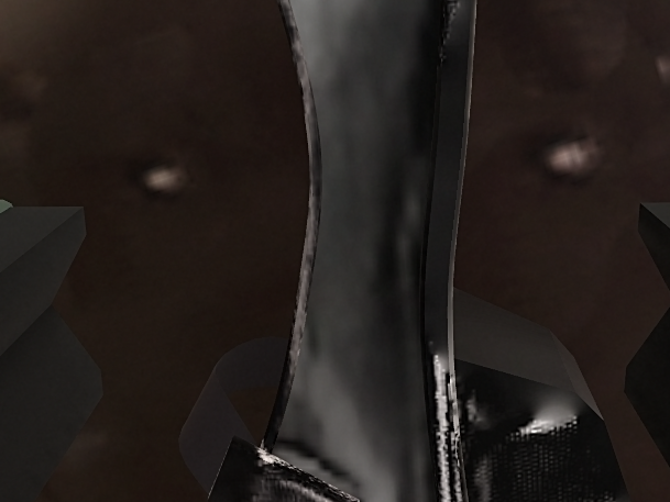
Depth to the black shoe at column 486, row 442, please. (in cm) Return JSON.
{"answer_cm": 15.7}
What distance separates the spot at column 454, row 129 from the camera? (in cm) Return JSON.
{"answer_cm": 13.8}
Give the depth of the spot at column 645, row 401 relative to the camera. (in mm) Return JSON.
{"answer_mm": 90}
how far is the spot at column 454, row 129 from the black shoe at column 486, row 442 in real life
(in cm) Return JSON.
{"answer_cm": 5.6}
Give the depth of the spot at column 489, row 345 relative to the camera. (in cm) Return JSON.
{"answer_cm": 16.9}
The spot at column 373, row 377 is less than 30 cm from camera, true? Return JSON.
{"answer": true}
